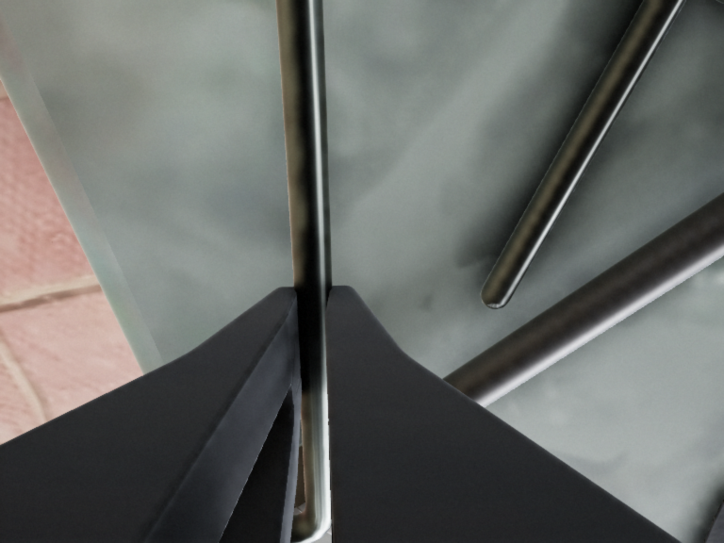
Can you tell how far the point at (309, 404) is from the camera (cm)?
The camera is 11.1 centimeters from the point at (309, 404).
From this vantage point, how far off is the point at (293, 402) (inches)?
Its depth is about 3.9 inches.
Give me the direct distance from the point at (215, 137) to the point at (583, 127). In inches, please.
2.4 inches or so.
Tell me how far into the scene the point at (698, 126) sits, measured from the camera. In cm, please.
13.2 centimeters.
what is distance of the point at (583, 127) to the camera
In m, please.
0.126 meters or so.
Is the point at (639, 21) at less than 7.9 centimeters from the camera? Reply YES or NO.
NO
